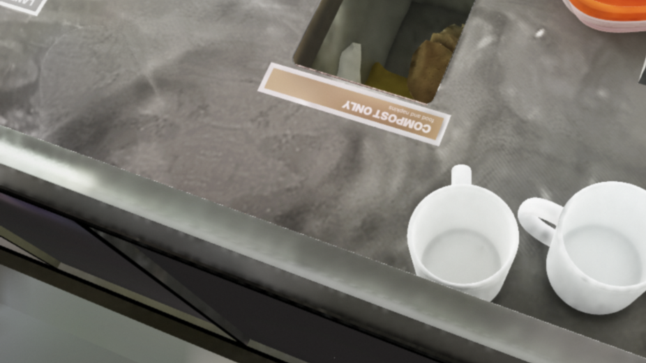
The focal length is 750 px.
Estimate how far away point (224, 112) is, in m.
0.703
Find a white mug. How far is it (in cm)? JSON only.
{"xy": [605, 249], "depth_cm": 60.9}
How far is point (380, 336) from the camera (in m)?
0.610
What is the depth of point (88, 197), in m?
0.577
